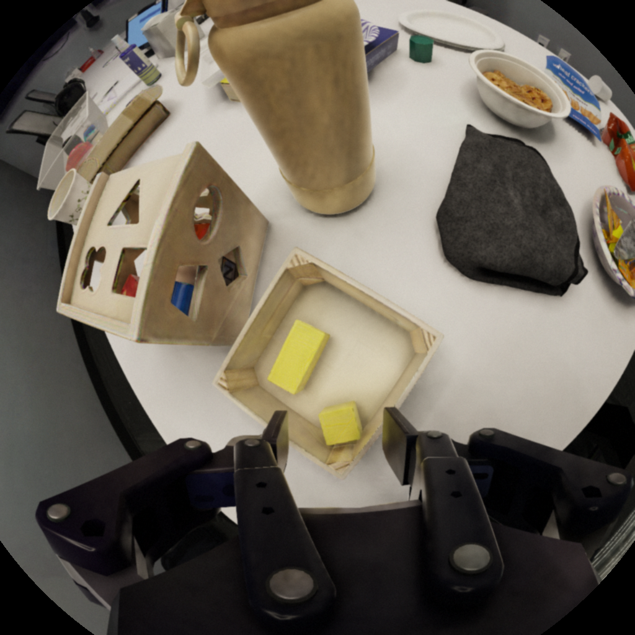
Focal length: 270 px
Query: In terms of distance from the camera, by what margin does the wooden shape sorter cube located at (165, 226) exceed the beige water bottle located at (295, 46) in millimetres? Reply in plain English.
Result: Around 59 mm, I think.
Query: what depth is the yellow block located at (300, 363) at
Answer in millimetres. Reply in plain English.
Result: The yellow block located at (300, 363) sits about 222 mm away.
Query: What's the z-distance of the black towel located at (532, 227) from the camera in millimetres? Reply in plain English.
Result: I'd say 173 mm.
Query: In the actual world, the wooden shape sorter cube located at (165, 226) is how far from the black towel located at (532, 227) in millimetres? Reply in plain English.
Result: I get 285 mm.
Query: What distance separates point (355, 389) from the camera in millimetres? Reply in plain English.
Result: The camera is 237 mm from point (355, 389).
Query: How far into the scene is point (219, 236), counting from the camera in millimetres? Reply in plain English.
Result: Approximately 196 mm.
